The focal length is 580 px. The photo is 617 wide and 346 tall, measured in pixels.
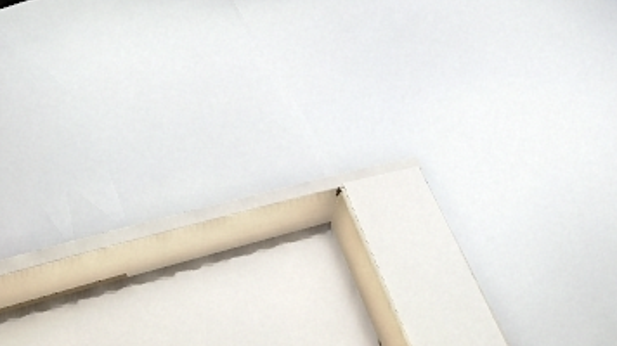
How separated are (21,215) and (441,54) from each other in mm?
203

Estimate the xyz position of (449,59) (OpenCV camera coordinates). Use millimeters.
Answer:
(71, -56, 292)

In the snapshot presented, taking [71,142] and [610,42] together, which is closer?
[71,142]

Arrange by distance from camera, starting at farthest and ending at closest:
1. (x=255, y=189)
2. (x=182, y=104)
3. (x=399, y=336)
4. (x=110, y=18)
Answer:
(x=110, y=18) > (x=182, y=104) > (x=255, y=189) > (x=399, y=336)

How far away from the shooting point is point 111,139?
0.257 m

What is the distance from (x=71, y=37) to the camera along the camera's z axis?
28.5cm

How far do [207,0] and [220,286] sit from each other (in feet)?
0.501

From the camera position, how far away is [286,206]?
0.720ft

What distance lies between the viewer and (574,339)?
22.1 centimetres

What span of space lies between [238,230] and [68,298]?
0.067 metres

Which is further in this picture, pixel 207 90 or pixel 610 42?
pixel 610 42

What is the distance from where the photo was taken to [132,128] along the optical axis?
0.260 metres

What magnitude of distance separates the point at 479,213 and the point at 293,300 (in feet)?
0.293

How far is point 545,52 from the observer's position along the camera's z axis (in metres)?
0.299

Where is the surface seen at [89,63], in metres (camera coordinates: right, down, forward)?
(-0.100, -0.050, 0.277)

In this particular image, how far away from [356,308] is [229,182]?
0.249ft

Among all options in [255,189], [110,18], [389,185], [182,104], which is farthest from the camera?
[110,18]

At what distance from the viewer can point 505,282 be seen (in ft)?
0.761

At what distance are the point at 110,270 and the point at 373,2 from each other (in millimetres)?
189

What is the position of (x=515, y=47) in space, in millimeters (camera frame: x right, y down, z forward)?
(106, -64, 299)

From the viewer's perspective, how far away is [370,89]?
280 millimetres

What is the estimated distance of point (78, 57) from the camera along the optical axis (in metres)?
0.279
